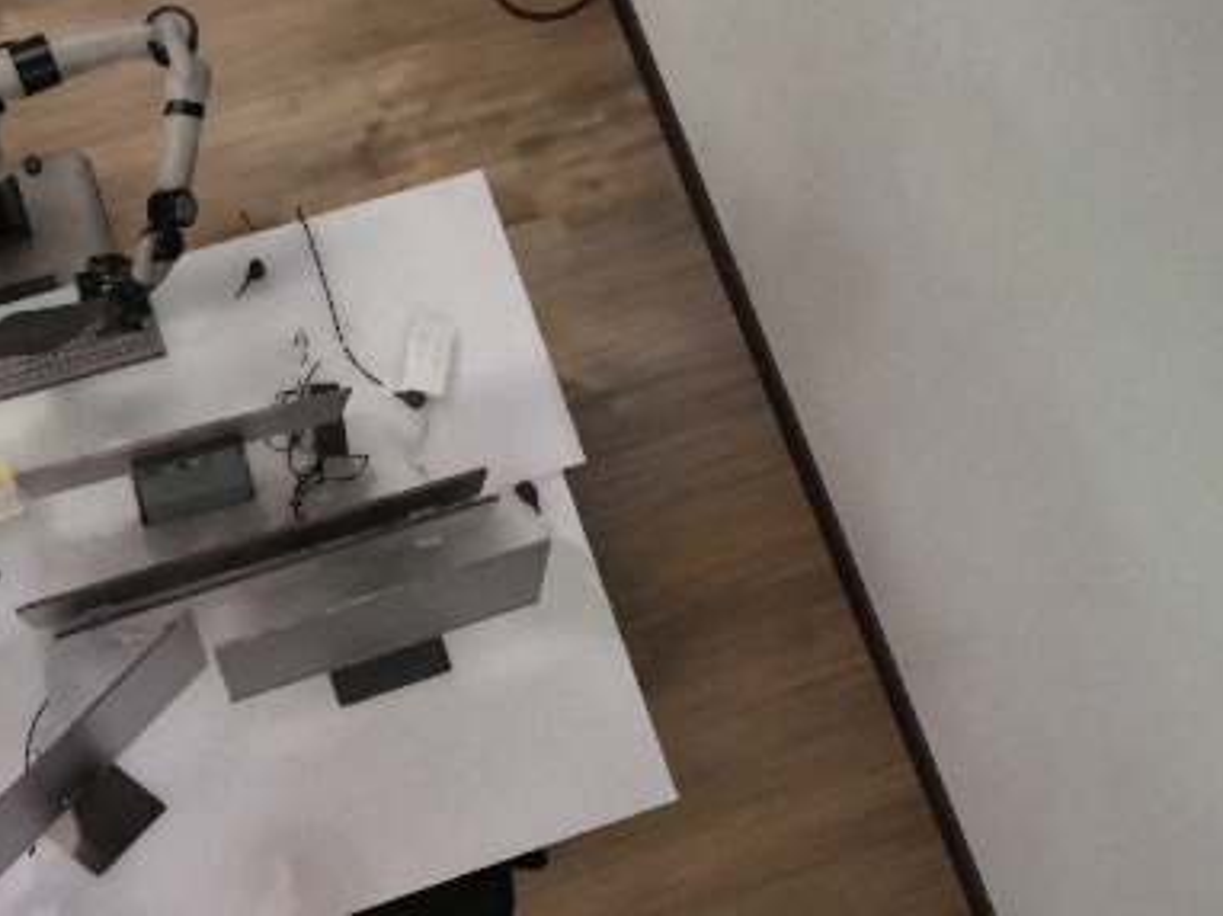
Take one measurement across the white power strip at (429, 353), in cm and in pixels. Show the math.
Actual size ≈ 13.3 cm
Edge pixels: (422, 390), (436, 321)
Apparent size = √((436 - 422)² + (390 - 321)²) = 70 px
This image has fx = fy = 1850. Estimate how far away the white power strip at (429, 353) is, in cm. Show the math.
Distance = focal length × actual size / apparent size = 1850 × 13.3 / 70 = 351.5 cm
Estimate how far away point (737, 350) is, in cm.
432.5
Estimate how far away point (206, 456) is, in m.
3.083
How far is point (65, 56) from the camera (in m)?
2.935
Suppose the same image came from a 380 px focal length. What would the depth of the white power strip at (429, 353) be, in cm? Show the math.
Distance = focal length × actual size / apparent size = 380 × 13.3 / 70 = 72.2 cm
